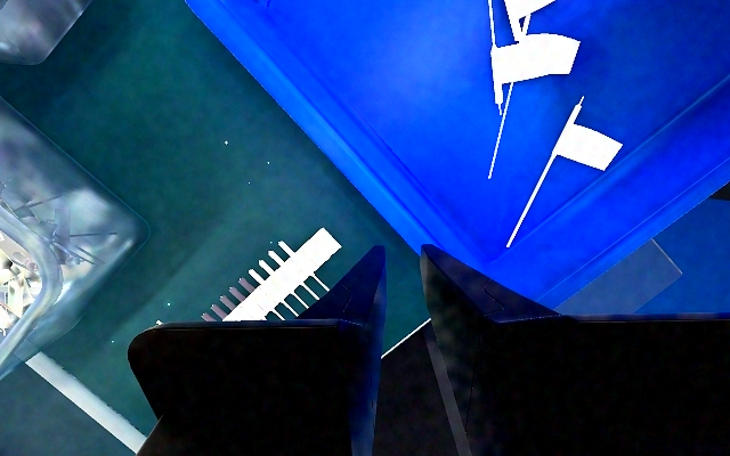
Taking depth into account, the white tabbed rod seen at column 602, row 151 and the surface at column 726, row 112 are five centimetres apart.
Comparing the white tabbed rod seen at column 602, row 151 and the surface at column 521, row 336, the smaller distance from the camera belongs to the surface at column 521, row 336.
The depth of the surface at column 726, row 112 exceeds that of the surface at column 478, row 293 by seven centimetres.
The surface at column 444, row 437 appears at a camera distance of thirty-one centimetres.
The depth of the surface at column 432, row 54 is fourteen centimetres.
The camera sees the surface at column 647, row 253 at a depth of forty-three centimetres.
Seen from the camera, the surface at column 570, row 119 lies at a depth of fifteen centimetres.
